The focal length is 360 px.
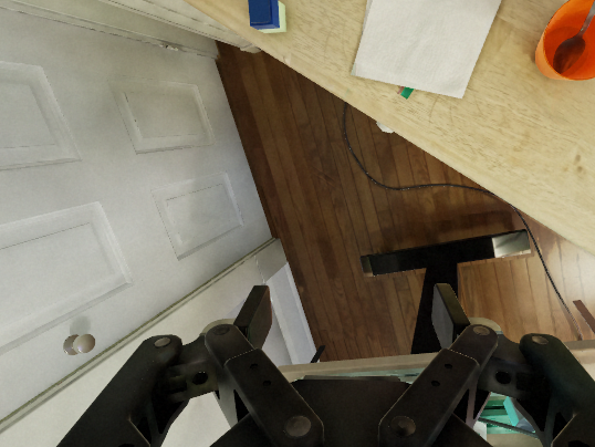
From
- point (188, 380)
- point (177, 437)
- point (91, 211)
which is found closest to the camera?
point (188, 380)

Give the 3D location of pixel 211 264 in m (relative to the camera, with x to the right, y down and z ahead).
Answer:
(-0.269, 0.143, 1.302)

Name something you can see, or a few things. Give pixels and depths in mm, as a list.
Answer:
- spoon [571, 53]: 359 mm

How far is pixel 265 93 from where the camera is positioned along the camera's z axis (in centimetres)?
151.4

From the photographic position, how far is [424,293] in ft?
3.600

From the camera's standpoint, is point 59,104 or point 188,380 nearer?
point 188,380

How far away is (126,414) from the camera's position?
105 mm

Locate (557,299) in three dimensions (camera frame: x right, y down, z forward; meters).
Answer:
(1.013, 0.294, 1.253)

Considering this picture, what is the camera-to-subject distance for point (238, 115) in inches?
62.65

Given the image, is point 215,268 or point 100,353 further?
point 215,268

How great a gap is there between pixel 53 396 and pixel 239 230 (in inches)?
30.84

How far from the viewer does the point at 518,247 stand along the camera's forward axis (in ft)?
3.815

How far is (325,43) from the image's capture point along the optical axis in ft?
1.592

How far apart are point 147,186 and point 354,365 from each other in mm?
788

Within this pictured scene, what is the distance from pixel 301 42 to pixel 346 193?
1.019 m

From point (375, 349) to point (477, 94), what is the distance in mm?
1429

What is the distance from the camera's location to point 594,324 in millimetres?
625

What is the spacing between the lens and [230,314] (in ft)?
4.374
